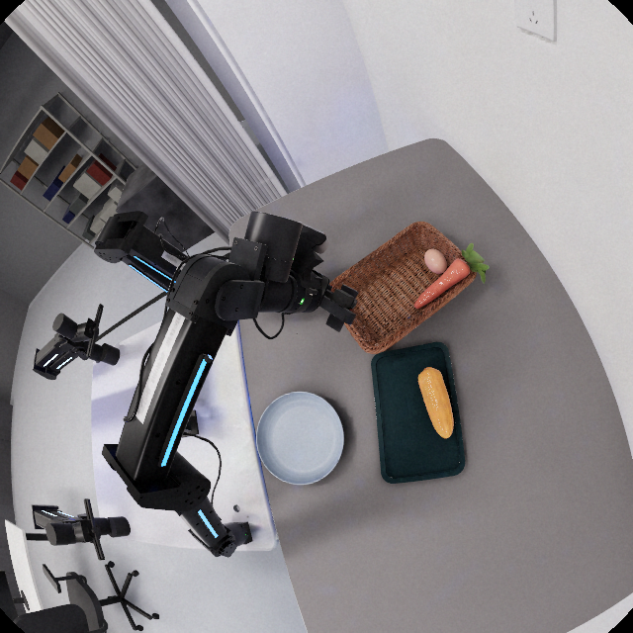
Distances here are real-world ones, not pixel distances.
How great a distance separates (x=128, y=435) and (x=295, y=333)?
0.485 metres

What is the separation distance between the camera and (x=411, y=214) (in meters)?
0.714

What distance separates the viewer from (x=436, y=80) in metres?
0.611

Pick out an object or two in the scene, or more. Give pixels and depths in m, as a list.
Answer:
- pink egg (431, 256): 0.590 m
- blue plate (298, 419): 0.611 m
- carrot (434, 290): 0.564 m
- corn (431, 383): 0.500 m

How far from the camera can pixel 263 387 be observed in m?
0.678

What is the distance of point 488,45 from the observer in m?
0.337

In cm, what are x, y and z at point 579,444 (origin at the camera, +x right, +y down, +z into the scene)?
(50.7, 24.7, 37.5)

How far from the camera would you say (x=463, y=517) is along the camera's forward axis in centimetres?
41.6

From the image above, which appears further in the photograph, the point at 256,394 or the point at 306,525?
the point at 256,394

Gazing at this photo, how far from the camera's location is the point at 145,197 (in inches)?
68.22

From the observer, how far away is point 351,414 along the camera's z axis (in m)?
0.580

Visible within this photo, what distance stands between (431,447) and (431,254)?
392mm

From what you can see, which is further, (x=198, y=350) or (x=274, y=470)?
(x=274, y=470)

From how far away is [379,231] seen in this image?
0.729m

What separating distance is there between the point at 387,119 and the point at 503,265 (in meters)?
1.131

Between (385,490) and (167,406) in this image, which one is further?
(385,490)

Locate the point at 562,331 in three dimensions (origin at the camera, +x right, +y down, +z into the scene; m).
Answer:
(0.512, 0.032, 0.469)

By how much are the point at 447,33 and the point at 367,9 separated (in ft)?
1.727
